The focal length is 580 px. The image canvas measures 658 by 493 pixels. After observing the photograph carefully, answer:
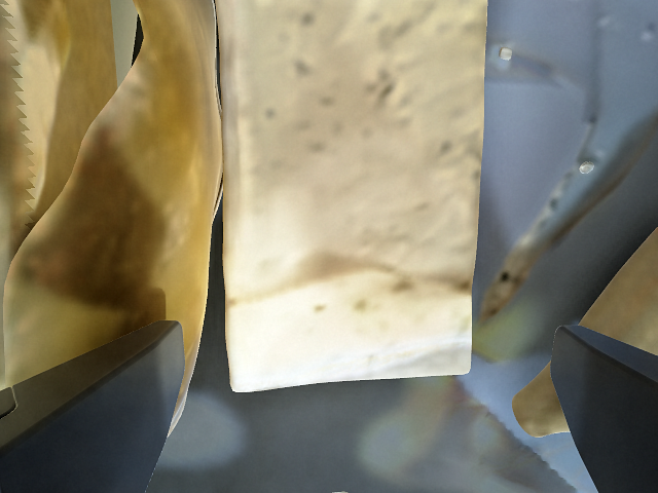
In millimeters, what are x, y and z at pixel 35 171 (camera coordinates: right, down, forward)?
(-50, -13, 99)

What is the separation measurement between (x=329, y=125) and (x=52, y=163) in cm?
5.1

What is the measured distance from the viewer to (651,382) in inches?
3.05

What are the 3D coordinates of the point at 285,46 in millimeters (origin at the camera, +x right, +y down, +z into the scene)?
(-8, -37, 109)

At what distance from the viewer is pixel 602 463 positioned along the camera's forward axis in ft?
0.29

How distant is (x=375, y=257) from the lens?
122mm

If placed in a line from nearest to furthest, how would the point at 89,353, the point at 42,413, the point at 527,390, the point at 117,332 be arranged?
the point at 42,413 → the point at 89,353 → the point at 117,332 → the point at 527,390

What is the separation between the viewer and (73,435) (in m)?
0.07

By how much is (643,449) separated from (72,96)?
0.11 metres

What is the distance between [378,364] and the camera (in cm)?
13.0

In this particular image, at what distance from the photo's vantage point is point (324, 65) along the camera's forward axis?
0.11 m

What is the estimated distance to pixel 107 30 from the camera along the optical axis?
129mm

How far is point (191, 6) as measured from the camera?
11.5 centimetres

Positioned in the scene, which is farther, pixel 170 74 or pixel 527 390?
pixel 527 390

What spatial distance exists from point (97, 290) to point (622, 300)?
0.373 feet

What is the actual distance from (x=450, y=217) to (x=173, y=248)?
56 mm

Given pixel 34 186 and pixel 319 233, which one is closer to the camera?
pixel 34 186
